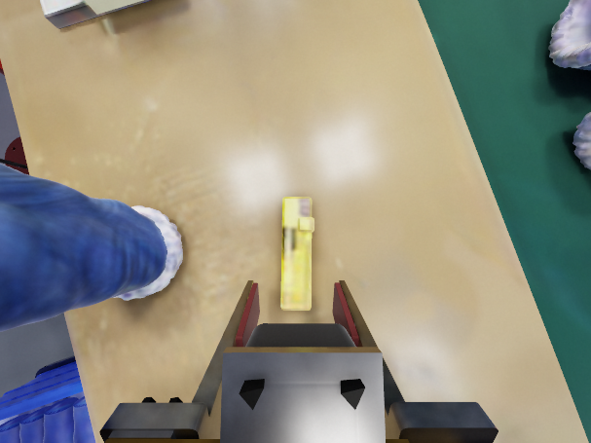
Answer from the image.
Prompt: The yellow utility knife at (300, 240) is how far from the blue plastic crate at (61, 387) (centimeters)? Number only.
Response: 68.0

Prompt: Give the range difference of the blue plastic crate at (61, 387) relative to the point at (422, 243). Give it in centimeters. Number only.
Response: 26.5

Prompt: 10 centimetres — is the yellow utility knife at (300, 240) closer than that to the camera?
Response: No.

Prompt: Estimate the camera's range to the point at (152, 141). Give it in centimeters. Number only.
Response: 18.3

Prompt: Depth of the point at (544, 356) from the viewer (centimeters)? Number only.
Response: 17.0

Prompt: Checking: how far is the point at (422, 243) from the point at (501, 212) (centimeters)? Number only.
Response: 8.1

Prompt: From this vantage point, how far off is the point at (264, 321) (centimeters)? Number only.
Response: 17.1

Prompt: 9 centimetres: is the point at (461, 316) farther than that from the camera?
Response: Yes.

